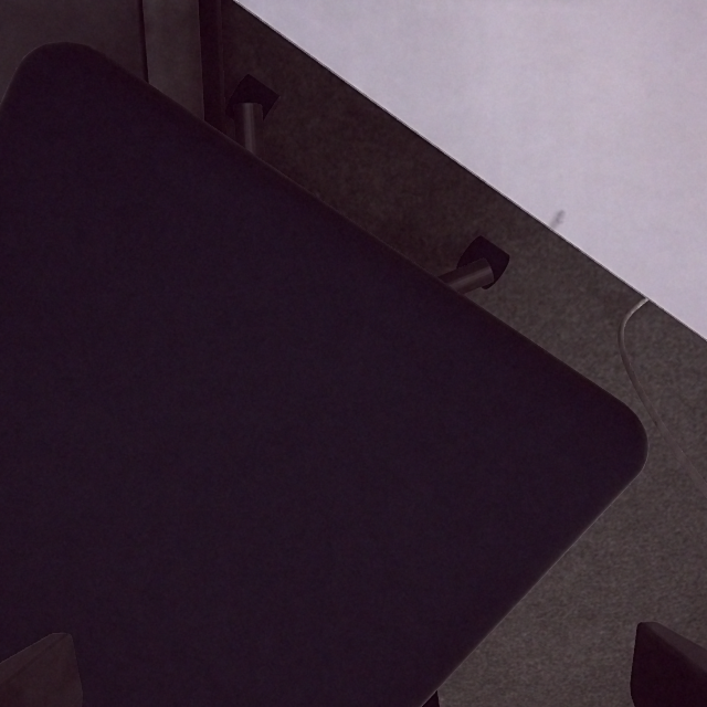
Q1. At what distance from the camera does the point at (147, 325) appear (inches)? Use a full sentence.
A1. The estimated depth of the point at (147, 325) from the camera is 16.9 inches.

Q2. Is the point at (504, 87) farther from the camera than the point at (56, 683), or is it the other way around? Use a full sentence.
A2. In terms of distance to the camera, between the point at (504, 87) and the point at (56, 683) the larger belongs to the point at (504, 87).

Q3. Which is the far one, the point at (396, 39) or the point at (141, 182)? Use a full sentence.
A3. As for the point at (396, 39) and the point at (141, 182), the farther away is the point at (141, 182).

Q4. Between the point at (582, 230) and the point at (267, 218), which is further from where the shot was taken? Use a full sentence.
A4. Comparing the point at (582, 230) and the point at (267, 218), the more distant object is the point at (267, 218).

